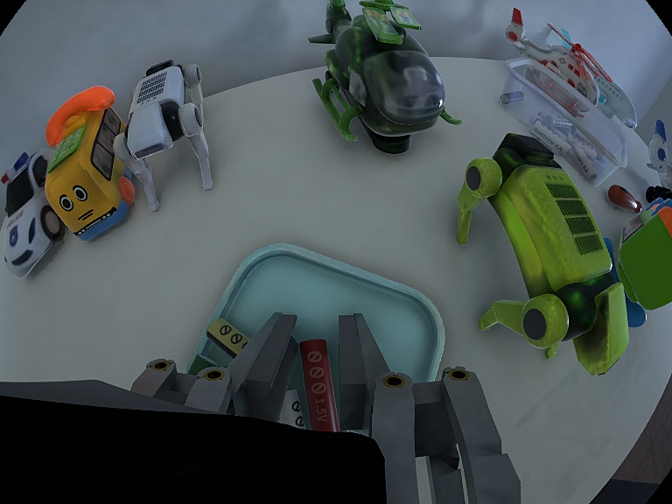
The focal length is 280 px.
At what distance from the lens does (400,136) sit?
7.85 inches

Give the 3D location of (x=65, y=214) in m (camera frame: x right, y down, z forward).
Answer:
(-0.212, -0.029, 0.140)

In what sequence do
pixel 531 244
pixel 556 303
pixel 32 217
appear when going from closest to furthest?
pixel 556 303, pixel 531 244, pixel 32 217

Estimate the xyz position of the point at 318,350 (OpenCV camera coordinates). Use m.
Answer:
(-0.009, 0.048, 0.128)

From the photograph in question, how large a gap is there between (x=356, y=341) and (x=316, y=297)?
0.056m

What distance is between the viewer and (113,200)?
16.2 centimetres

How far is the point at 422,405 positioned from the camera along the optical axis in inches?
2.37

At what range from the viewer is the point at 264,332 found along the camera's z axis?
0.355 feet

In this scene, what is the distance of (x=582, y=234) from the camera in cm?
8.8

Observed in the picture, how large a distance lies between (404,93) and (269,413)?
17.7 centimetres

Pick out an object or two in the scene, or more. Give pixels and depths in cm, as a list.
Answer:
- yellow toy phone [78, 197]: 13.9 cm
- green toy helicopter [381, 46]: 14.4 cm
- red battery [313, 372]: 12.3 cm
- lime green robot dog [555, 261]: 9.2 cm
- white robot dog [164, 105]: 14.5 cm
- clear plastic box [568, 117]: 18.6 cm

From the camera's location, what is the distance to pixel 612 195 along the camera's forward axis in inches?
7.46

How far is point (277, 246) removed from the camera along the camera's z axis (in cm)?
16.3

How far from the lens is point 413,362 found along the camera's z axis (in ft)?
0.451

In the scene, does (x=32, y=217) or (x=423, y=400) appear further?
(x=32, y=217)

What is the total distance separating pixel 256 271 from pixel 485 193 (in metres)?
0.136

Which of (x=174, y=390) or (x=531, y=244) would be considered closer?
(x=174, y=390)
